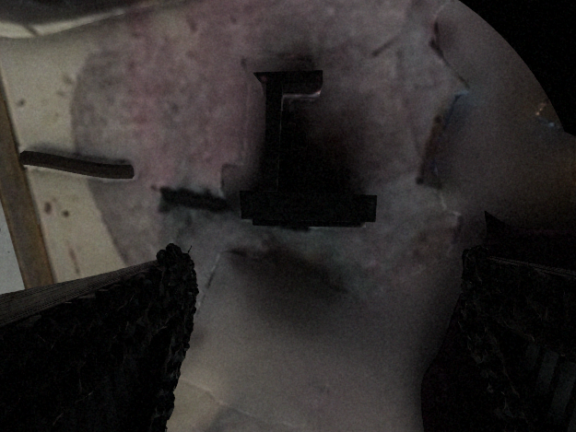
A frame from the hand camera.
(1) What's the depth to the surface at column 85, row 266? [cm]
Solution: 15.8
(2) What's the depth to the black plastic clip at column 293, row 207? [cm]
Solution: 13.9
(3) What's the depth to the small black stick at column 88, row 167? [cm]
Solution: 15.1
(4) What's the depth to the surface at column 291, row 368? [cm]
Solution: 16.0
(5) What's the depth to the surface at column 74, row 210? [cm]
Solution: 15.7
